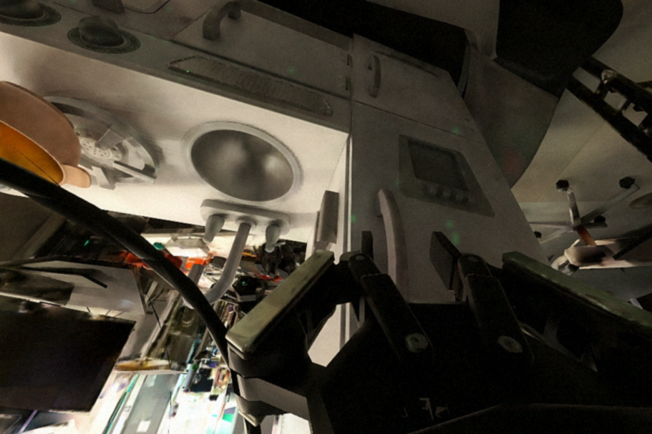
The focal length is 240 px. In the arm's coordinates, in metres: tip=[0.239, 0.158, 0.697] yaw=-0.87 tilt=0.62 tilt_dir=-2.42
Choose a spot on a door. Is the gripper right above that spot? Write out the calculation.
Door: at (227, 33)
Going straight down, the gripper lands at: (368, 5)
Gap right in the picture: about -0.221 m
Gap up in the picture: about 0.032 m (measured parallel to the ground, though from here the point appears below the landing spot)
Picture right, in the arm's axes = (cos(yaw), sin(yaw)) = (cos(-0.87), sin(-0.87)) = (0.645, -0.764)
Picture up, in the arm's axes = (-sin(yaw), cos(yaw)) = (0.764, 0.645)
Move = gap right * picture right + gap up * picture up = -0.221 * (0.645, -0.764) + 0.032 * (0.764, 0.645) = (-0.118, 0.189) m
Target = tip + move = (0.239, 0.158) + (-0.118, 0.189) = (0.121, 0.347) m
Distance to move = sqrt((-0.118)^2 + 0.189^2) = 0.223 m
Lined up (within 0.02 m)? 0.223 >= 0.02, so no
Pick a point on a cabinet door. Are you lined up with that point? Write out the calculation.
Cabinet door: at (385, 75)
Going straight down, the gripper lands at: (368, 5)
Gap right in the picture: about 0.026 m
Gap up in the picture: about -0.060 m
Picture right, in the arm's axes = (cos(yaw), sin(yaw)) = (cos(-0.87), sin(-0.87)) = (0.645, -0.764)
Picture up, in the arm's axes = (-sin(yaw), cos(yaw)) = (0.764, 0.645)
Move = gap right * picture right + gap up * picture up = 0.026 * (0.645, -0.764) + (-0.060) * (0.764, 0.645) = (-0.029, -0.059) m
Target = tip + move = (0.239, 0.158) + (-0.029, -0.059) = (0.210, 0.099) m
Distance to move = sqrt((-0.029)^2 + (-0.059)^2) = 0.066 m
Lined up (within 0.02 m)? 0.066 >= 0.02, so no
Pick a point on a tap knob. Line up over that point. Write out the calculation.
Tap knob: at (214, 223)
Going straight down, the gripper lands at: (368, 5)
Gap right in the picture: about -0.273 m
Gap up in the picture: about -0.181 m
Picture right, in the arm's axes = (cos(yaw), sin(yaw)) = (cos(-0.87), sin(-0.87)) = (0.645, -0.764)
Picture up, in the arm's axes = (-sin(yaw), cos(yaw)) = (0.764, 0.645)
Move = gap right * picture right + gap up * picture up = -0.273 * (0.645, -0.764) + (-0.181) * (0.764, 0.645) = (-0.314, 0.092) m
Target = tip + move = (0.239, 0.158) + (-0.314, 0.092) = (-0.075, 0.250) m
Distance to move = sqrt((-0.314)^2 + 0.092^2) = 0.327 m
Lined up already (within 0.02 m)? 0.327 >= 0.02, so no
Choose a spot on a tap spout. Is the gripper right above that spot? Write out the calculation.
Tap spout: at (235, 251)
Going straight down, the gripper lands at: (368, 5)
Gap right in the picture: about -0.232 m
Gap up in the picture: about -0.199 m
Picture right, in the arm's axes = (cos(yaw), sin(yaw)) = (cos(-0.87), sin(-0.87)) = (0.645, -0.764)
Picture up, in the arm's axes = (-sin(yaw), cos(yaw)) = (0.764, 0.645)
Move = gap right * picture right + gap up * picture up = -0.232 * (0.645, -0.764) + (-0.199) * (0.764, 0.645) = (-0.302, 0.049) m
Target = tip + move = (0.239, 0.158) + (-0.302, 0.049) = (-0.063, 0.207) m
Distance to move = sqrt((-0.302)^2 + 0.049^2) = 0.306 m
Lined up (within 0.02 m)? 0.306 >= 0.02, so no
